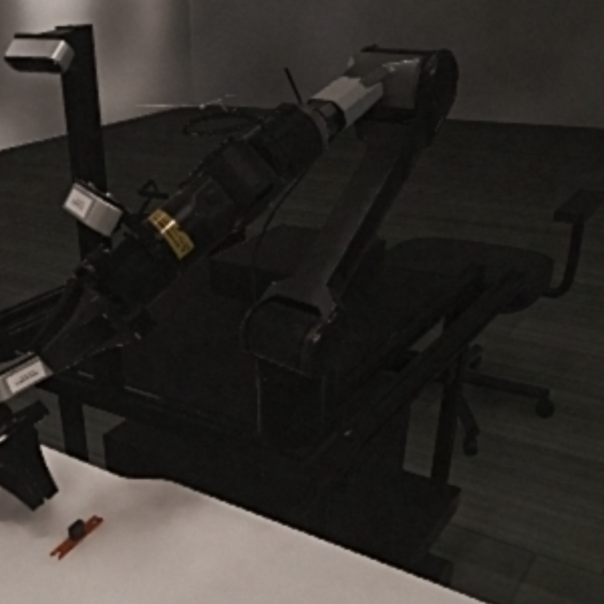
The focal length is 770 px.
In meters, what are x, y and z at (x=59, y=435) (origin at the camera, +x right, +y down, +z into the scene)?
(-0.766, 0.420, 2.339)

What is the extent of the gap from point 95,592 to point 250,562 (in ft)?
0.502

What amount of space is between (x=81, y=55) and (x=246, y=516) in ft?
1.789

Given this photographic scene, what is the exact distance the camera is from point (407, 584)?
711 millimetres

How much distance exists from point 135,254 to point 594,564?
1.638m

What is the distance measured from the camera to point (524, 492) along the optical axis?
216.2 cm

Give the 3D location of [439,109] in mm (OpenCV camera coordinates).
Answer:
(132, -186, 840)

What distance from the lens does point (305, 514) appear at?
4.084 ft

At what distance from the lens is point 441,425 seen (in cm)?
164.8

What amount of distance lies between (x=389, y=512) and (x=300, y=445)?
861 mm

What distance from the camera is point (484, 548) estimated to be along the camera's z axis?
192.4 cm

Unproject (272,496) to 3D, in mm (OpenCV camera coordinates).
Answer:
(-45, 308, 1201)

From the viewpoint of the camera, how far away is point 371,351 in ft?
3.831

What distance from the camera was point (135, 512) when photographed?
2.600 ft

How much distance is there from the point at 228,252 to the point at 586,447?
4.765 feet

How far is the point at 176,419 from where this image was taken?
102.6 centimetres

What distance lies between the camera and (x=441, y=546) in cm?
192.2

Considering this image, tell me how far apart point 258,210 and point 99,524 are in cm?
36.3
